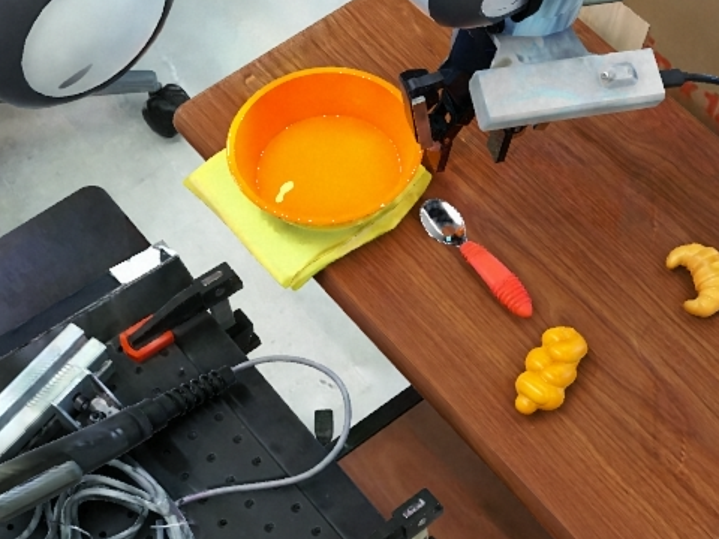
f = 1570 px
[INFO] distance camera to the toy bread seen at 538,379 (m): 1.18
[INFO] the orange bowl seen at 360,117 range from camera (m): 1.35
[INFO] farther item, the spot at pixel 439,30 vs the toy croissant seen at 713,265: spot at pixel 439,30
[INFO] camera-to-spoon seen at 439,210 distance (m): 1.30
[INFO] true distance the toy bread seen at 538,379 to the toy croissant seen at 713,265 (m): 0.17
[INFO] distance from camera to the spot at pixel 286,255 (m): 1.28
